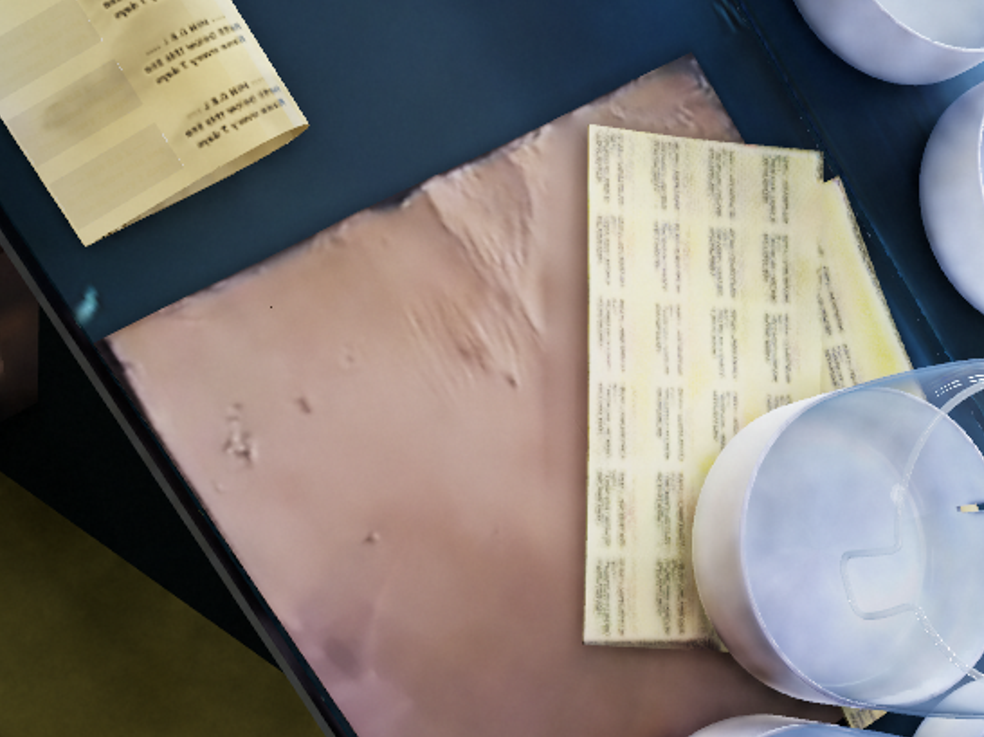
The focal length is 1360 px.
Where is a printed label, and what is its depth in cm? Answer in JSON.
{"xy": [96, 186], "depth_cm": 67.1}
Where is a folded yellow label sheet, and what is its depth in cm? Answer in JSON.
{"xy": [177, 85], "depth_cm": 67.5}
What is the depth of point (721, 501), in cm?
74.0
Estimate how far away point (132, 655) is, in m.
1.067
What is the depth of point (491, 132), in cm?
77.6
